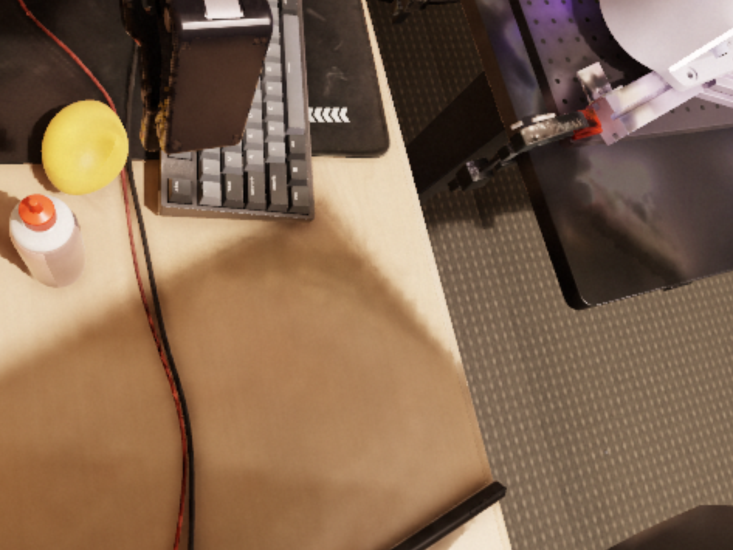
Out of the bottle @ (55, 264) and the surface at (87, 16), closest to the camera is the bottle @ (55, 264).
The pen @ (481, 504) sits 48.8 cm from the camera.
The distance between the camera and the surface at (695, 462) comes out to 161.3 cm.
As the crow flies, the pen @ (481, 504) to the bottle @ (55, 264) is 37.7 cm.
